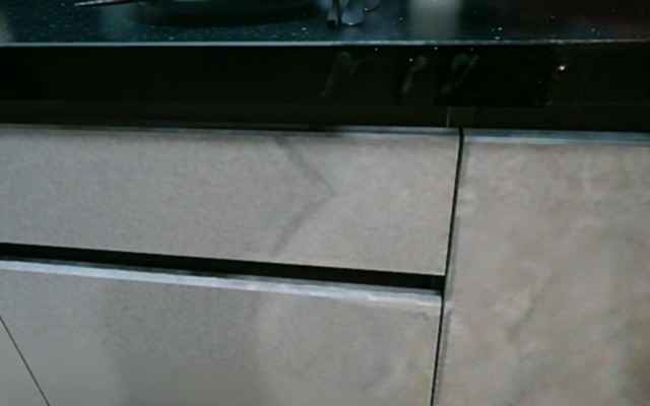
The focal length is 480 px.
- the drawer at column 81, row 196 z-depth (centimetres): 44.7
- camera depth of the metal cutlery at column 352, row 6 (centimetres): 38.4
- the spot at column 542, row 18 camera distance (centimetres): 35.2
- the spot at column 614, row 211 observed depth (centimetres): 36.4
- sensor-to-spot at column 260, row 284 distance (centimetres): 47.5
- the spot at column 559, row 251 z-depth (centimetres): 39.1
